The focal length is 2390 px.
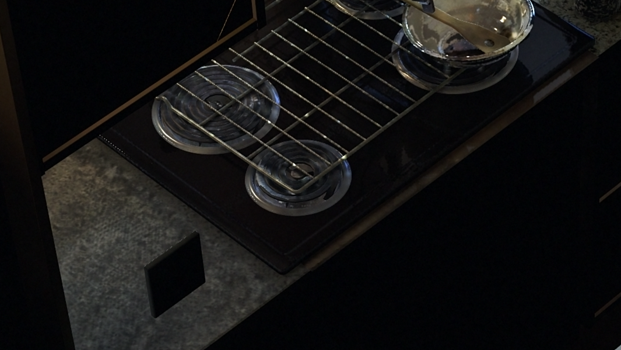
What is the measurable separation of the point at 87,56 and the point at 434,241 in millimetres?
1175

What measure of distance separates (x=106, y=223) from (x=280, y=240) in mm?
312

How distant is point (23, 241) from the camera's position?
3518mm

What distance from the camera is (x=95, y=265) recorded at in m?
4.088

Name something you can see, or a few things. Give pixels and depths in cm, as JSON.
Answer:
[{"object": "wooden spoon", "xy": [476, 35], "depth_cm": 434.1}, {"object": "metal wire rack", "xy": [354, 16], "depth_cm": 446.1}]

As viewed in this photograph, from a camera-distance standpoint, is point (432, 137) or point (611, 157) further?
point (611, 157)

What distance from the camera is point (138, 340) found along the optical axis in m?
3.963

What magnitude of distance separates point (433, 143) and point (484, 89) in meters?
0.165

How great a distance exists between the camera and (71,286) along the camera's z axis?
4058 millimetres

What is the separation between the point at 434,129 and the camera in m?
4.259

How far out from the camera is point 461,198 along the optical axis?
4.364 meters

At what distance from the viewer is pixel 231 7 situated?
3.548 meters

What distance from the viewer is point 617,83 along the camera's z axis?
4507 millimetres

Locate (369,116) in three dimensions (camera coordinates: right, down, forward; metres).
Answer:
(0.106, -0.105, 4.293)

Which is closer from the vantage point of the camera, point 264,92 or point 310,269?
point 310,269

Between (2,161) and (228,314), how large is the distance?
70.1cm

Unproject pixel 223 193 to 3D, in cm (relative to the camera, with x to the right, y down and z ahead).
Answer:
(-15.3, 3.3, 417.9)

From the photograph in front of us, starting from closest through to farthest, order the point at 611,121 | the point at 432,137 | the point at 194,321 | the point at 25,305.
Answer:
1. the point at 25,305
2. the point at 194,321
3. the point at 432,137
4. the point at 611,121
